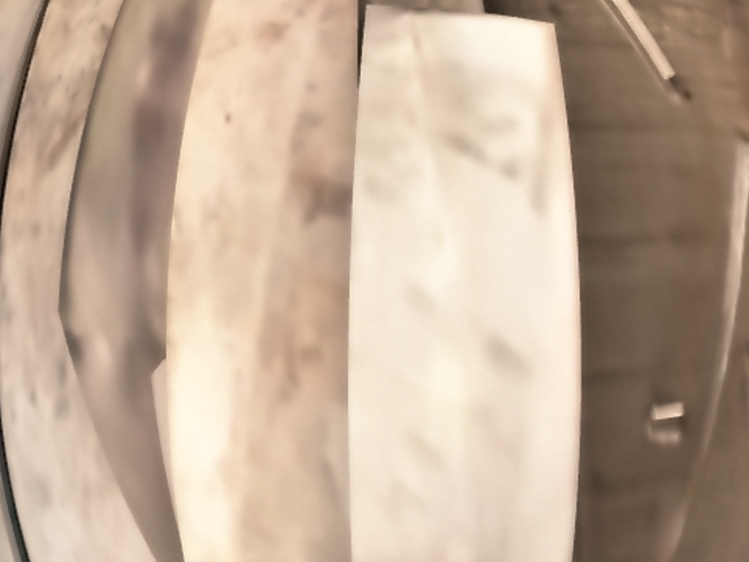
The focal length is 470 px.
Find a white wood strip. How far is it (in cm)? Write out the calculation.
Pixel: (462, 382)
Edge pixels: (348, 379), (580, 379)
Size in pixels = 580 - 348 = 232 px
True size ~ 5.1 cm
Distance from the camera = focal length * true size / size in pixels = 470 * 5.1 / 232 = 10.3 cm
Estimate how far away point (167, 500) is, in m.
0.121
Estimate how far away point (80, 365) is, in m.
0.121
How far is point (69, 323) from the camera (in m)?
0.122
